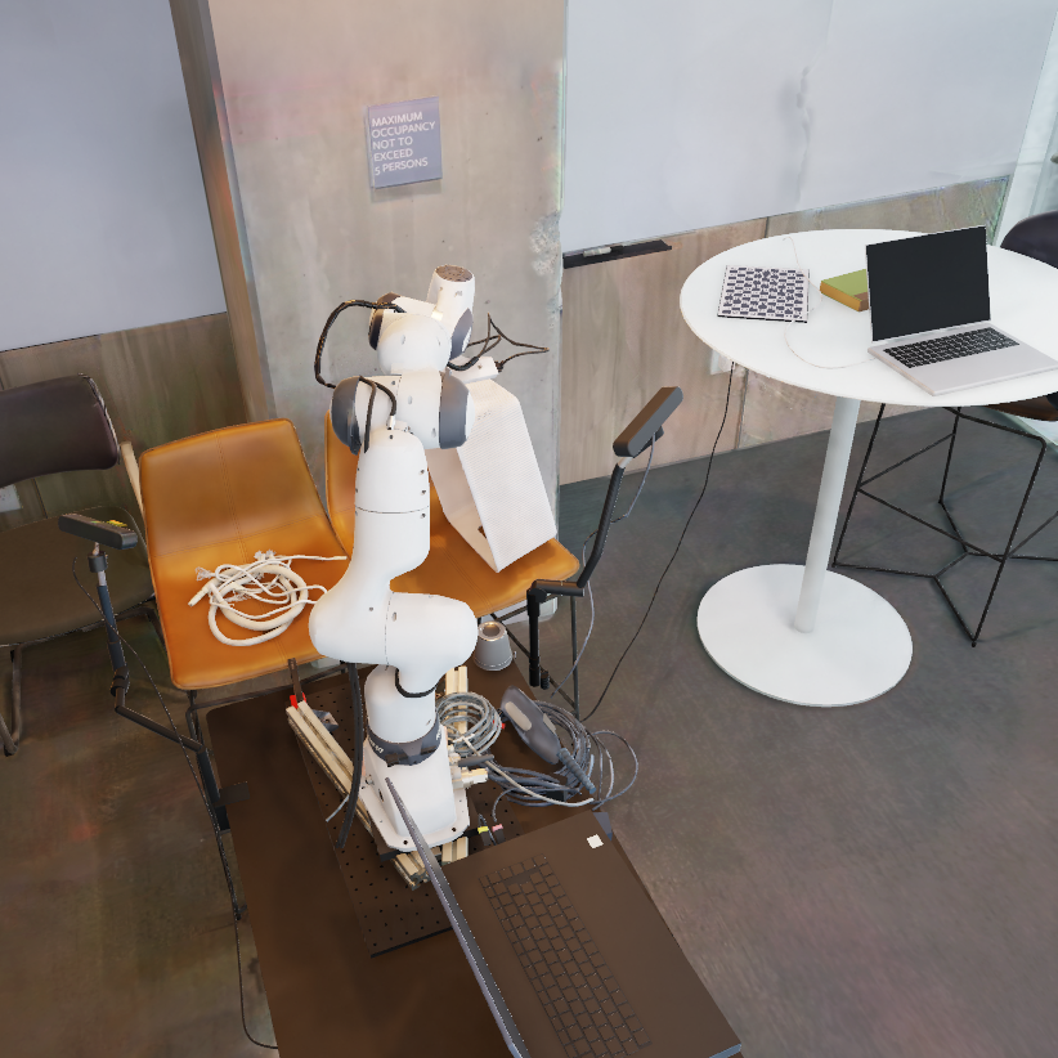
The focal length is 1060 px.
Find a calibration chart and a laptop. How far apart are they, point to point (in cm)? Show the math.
Calibration chart: at (788, 291), depth ≈ 260.4 cm
Laptop: at (924, 278), depth ≈ 233.1 cm
Gap in the image plane ≈ 20.1 cm
Depth gap = 260.4 - 233.1 = 27.3 cm
Total distance = √(gap in the image plane² + depth gap²) = √(20.1² + 27.3²) = 33.9 cm
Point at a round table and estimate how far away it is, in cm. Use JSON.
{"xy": [848, 662], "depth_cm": 298.5}
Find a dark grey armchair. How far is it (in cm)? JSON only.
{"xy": [32, 564], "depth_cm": 290.9}
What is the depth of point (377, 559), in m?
1.533
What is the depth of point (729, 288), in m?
2.641
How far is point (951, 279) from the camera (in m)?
2.348
